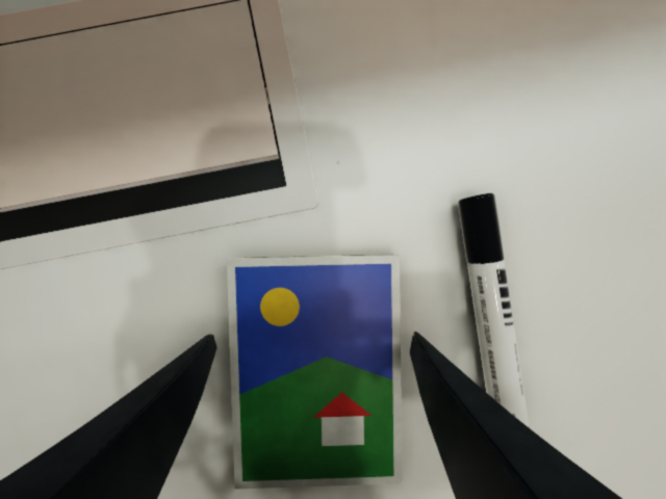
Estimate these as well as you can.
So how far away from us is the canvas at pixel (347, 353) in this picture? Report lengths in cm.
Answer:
10.7cm
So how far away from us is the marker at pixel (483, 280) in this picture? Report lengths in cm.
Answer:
10.4cm
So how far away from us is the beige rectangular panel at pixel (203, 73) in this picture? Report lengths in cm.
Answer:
11.1cm
